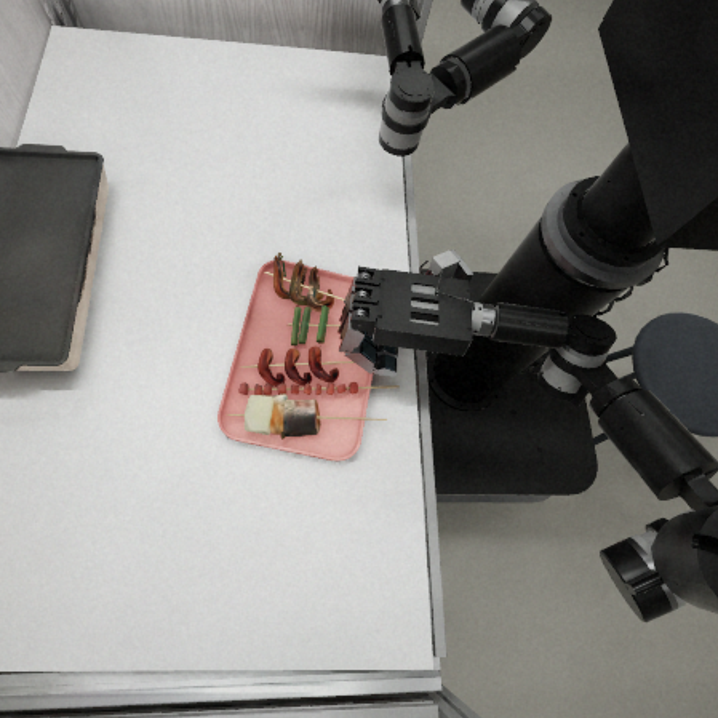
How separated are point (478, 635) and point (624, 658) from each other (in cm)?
41.5

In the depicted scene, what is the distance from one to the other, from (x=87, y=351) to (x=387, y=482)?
1.603ft

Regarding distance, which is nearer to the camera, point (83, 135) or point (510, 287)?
point (510, 287)

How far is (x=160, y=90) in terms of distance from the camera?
36.63 inches

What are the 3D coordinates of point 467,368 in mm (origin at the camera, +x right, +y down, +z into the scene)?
(219, 19, 996)

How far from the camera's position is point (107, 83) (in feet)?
3.016

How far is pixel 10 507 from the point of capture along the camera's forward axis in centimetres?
63.8

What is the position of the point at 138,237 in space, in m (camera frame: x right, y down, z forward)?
(-0.366, -0.201, 0.810)

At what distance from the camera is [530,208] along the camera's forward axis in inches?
75.26

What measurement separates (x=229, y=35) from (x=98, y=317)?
0.693 meters

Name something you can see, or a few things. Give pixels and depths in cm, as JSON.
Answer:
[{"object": "pink tray", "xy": [341, 443], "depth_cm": 72.6}, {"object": "red meat skewer", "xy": [280, 387], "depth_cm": 73.2}, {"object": "brown shrimp skewer", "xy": [312, 296], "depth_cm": 78.8}, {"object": "green bean skewer", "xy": [306, 322], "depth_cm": 77.2}]

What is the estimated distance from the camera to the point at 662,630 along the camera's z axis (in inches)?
55.35

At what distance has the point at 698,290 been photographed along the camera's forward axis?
1874 mm

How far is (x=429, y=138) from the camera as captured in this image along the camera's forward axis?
1976mm

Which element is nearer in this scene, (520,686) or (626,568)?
(626,568)

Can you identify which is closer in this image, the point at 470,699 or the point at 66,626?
the point at 66,626

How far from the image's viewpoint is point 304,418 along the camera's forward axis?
711 mm

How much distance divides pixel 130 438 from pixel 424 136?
1730 millimetres
